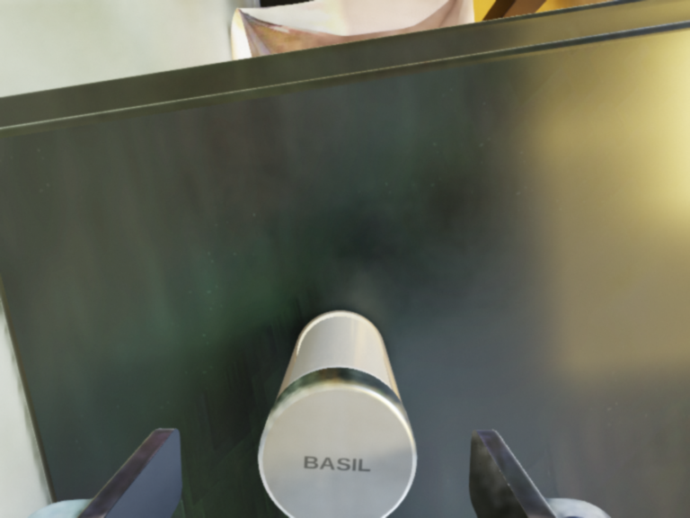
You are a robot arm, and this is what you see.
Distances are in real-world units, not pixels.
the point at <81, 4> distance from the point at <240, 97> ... 23 cm.
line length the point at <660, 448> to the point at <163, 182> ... 28 cm.
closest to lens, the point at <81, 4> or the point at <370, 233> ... The point at <370, 233>.
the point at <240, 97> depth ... 19 cm.
